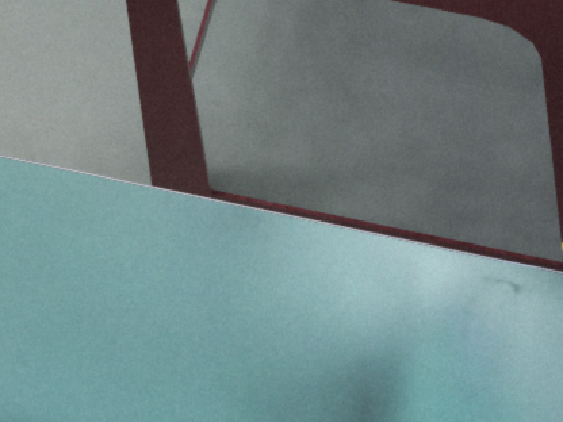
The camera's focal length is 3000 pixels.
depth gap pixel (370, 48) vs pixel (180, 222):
3 ft
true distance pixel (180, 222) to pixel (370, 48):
3 ft
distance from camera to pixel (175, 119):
6 ft
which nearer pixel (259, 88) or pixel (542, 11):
pixel (542, 11)
